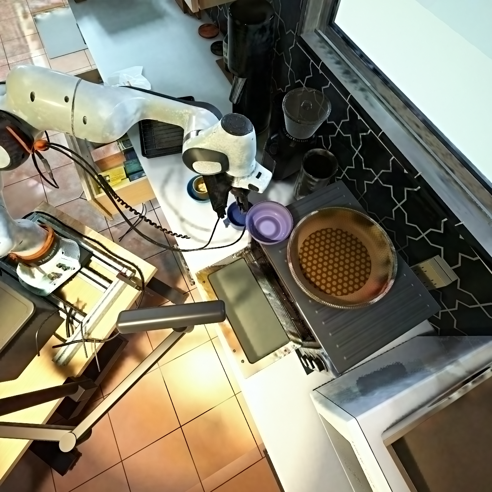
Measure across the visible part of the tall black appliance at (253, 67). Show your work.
True span ~ 14.9 cm
Edges: (228, 67), (272, 67)
Span in pixels = 272 - 228 = 44 px
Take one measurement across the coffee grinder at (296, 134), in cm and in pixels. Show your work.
True span ~ 14.6 cm
Edges: (279, 127), (315, 143)
Span in pixels = sqrt((315 - 279)**2 + (143 - 127)**2) = 39 px
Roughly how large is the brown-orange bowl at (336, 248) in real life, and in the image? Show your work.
True span ~ 25.1 cm
Edges: (289, 237), (394, 279)
Span in pixels = sqrt((394 - 289)**2 + (279 - 237)**2) = 113 px
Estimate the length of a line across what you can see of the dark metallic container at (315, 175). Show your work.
True span ~ 10.5 cm
Edges: (299, 171), (329, 180)
Span in pixels = sqrt((329 - 299)**2 + (180 - 171)**2) = 31 px
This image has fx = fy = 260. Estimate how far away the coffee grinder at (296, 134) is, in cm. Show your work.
Distance from the camera = focal length * true span / span in pixels = 260 * 14.6 / 39 = 97.3 cm
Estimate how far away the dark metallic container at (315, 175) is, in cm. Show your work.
Distance from the camera = focal length * true span / span in pixels = 260 * 10.5 / 31 = 88.1 cm
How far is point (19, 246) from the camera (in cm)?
75.8
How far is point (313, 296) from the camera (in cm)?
55.8
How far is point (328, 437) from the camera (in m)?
0.731
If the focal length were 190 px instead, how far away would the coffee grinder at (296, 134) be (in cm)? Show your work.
Distance from the camera = focal length * true span / span in pixels = 190 * 14.6 / 39 = 71.1 cm
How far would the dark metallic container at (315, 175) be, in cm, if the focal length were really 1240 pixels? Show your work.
Distance from the camera = focal length * true span / span in pixels = 1240 * 10.5 / 31 = 420.0 cm
